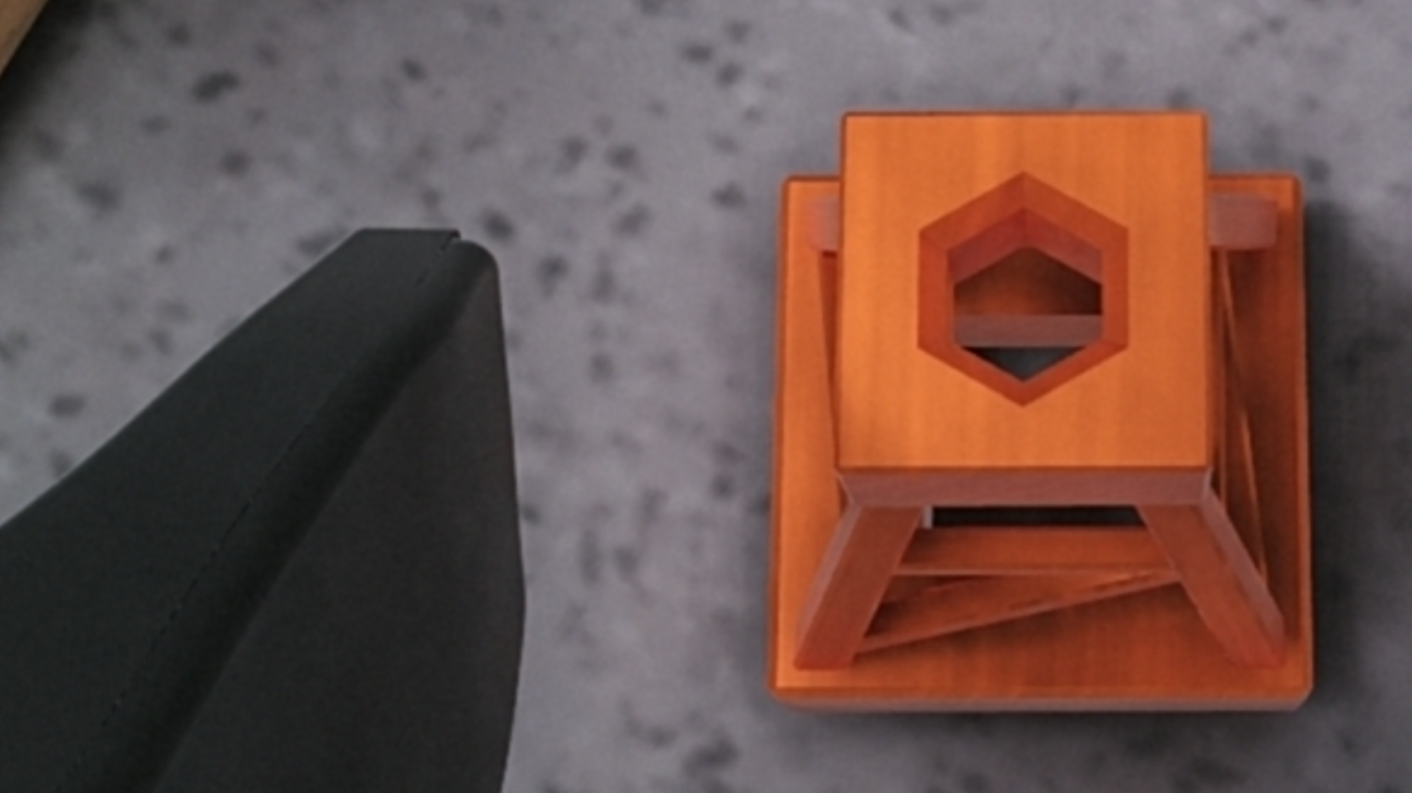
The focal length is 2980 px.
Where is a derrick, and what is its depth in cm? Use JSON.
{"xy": [1173, 241], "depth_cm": 13.6}
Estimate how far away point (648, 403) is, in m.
0.18
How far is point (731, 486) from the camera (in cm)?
17.5
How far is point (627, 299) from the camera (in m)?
0.18
